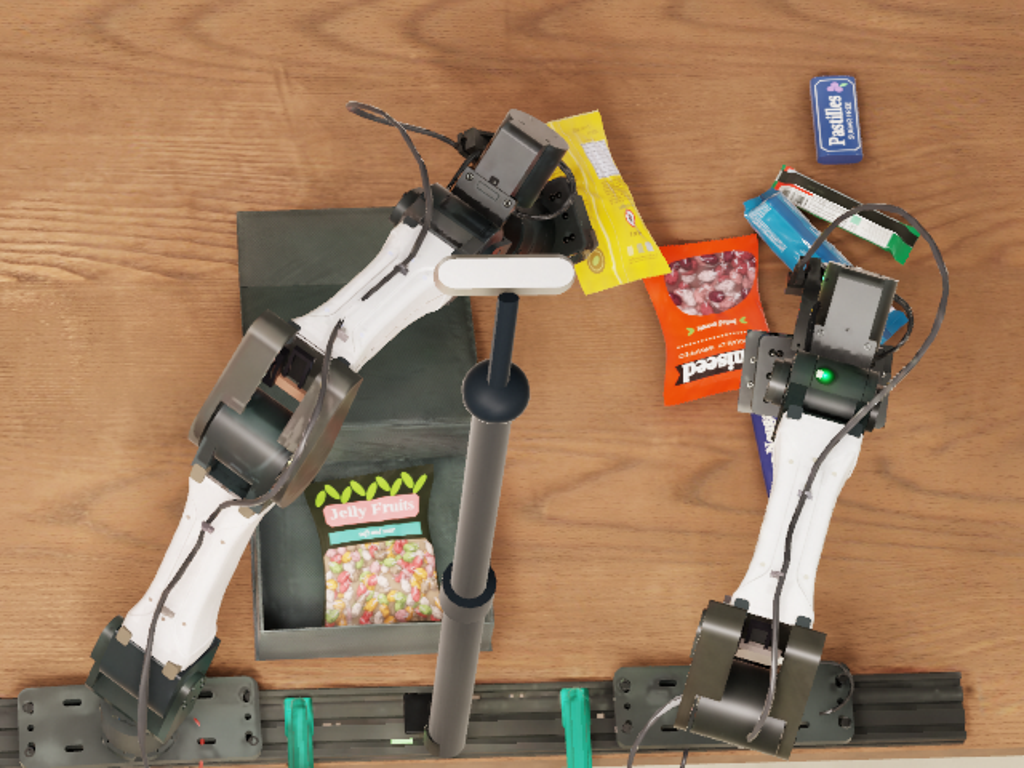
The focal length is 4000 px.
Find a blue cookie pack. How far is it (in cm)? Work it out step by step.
Position in the image: (783, 215)
Edges: (764, 240), (798, 209)
Span in the image = √((798 − 764)² + (240 − 209)²) = 46 px
Physical span ≈ 4.0 cm
Depth = focal length × physical span ÷ span in the image = 4000 × 4.0 ÷ 46 = 347.8 cm
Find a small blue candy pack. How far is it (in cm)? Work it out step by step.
Position in the image: (845, 149)
Edges: (831, 75), (840, 164)
Span in the image = √((840 − 831)² + (164 − 75)²) = 89 px
Physical span ≈ 8.3 cm
Depth = focal length × physical span ÷ span in the image = 4000 × 8.3 ÷ 89 = 373.0 cm
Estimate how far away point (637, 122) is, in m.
3.613
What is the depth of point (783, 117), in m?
3.625
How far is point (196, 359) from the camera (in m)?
3.498
